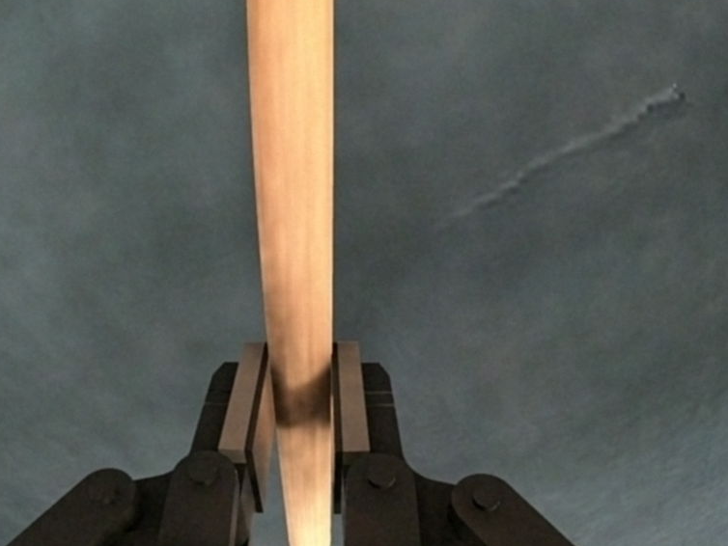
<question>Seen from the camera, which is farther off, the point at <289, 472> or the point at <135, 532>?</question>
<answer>The point at <289, 472></answer>
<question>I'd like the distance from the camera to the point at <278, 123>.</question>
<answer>3.1 inches</answer>
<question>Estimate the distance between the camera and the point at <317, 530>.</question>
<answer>5.4 inches</answer>
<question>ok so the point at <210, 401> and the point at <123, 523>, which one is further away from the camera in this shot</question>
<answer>The point at <210, 401></answer>
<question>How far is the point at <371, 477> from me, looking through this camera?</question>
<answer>3.0 inches</answer>
